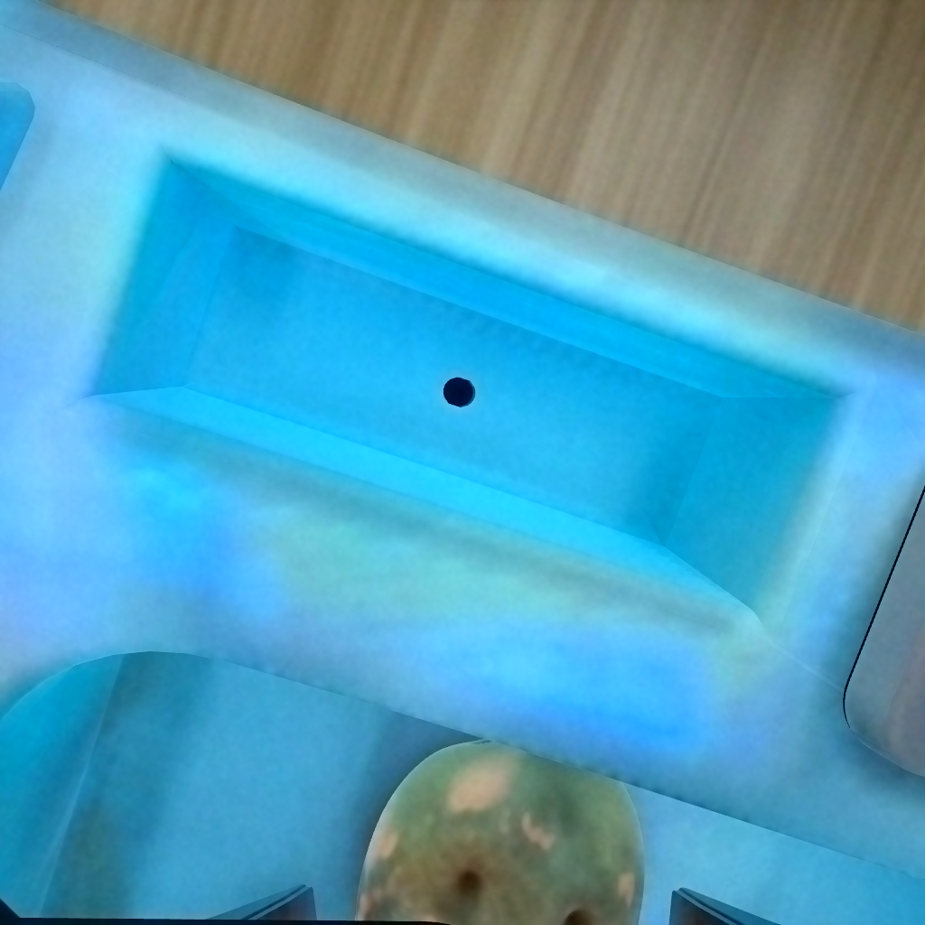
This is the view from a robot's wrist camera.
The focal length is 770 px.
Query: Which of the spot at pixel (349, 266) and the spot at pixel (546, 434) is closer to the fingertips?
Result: the spot at pixel (546, 434)
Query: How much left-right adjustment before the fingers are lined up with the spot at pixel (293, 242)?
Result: left by 3.3 centimetres
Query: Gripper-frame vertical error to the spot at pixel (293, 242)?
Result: up by 11.9 centimetres
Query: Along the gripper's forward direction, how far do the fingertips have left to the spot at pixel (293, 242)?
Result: ~2.1 centimetres
